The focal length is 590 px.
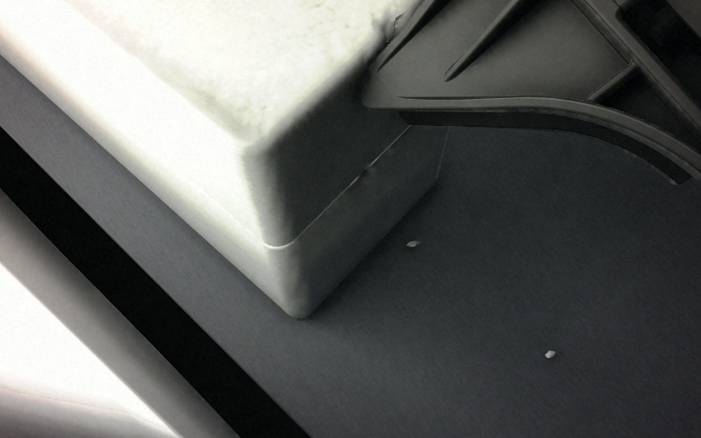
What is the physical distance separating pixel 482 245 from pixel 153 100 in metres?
0.24

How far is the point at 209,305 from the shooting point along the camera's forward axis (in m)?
0.37

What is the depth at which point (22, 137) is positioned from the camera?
0.43m

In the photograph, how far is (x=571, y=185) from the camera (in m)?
0.41

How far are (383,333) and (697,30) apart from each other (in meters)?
0.24

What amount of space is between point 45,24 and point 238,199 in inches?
4.66

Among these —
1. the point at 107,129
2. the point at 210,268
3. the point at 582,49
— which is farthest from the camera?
the point at 210,268

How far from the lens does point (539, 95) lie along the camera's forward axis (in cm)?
18.4

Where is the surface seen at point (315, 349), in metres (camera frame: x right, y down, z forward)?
(-0.021, 0.080, 0.361)

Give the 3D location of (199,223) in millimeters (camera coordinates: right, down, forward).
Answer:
(-91, 3, 356)

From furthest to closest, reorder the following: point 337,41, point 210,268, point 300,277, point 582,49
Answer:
point 210,268
point 300,277
point 337,41
point 582,49

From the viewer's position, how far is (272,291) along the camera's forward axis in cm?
34.6

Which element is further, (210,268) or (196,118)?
(210,268)

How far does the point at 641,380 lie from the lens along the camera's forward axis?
350mm

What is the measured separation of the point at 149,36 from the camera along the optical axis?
0.705ft

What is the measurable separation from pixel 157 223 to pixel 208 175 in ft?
0.56

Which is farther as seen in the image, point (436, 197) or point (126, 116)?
point (436, 197)

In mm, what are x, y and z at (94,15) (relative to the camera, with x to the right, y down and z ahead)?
(-95, -75, 219)

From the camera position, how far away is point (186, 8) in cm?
22.1

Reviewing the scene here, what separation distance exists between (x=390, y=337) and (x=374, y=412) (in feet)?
0.15

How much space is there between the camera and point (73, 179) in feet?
1.36

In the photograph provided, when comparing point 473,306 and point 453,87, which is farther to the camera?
point 473,306

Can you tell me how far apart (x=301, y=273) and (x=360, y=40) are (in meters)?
0.13
